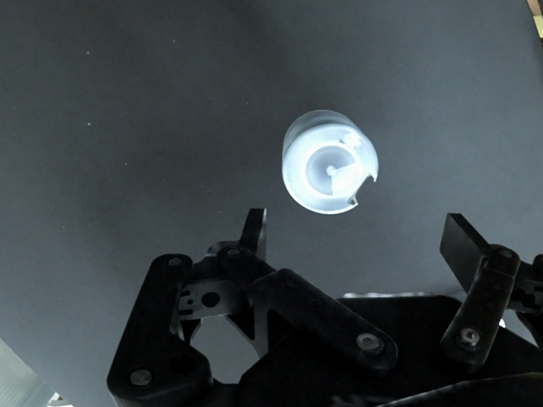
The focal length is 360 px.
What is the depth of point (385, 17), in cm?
21.5
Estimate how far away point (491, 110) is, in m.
0.24
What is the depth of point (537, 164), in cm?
26.2
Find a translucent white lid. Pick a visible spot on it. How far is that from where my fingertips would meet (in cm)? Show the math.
Where the fingertips would meet: pixel (354, 216), depth ≈ 17.3 cm
Translucent white lid: pixel (339, 150), depth ≈ 20.6 cm
Ahead = object depth - fingertip depth = 20.6 - 17.3 = 3.3 cm
Right of the fingertips ≈ -0.3 cm
Down from the fingertips ≈ -3.9 cm
Straight-line distance = sqrt(ahead^2 + right^2 + down^2) = sqrt(3.3^2 + (-0.3)^2 + (-3.9)^2) = 5.1 cm
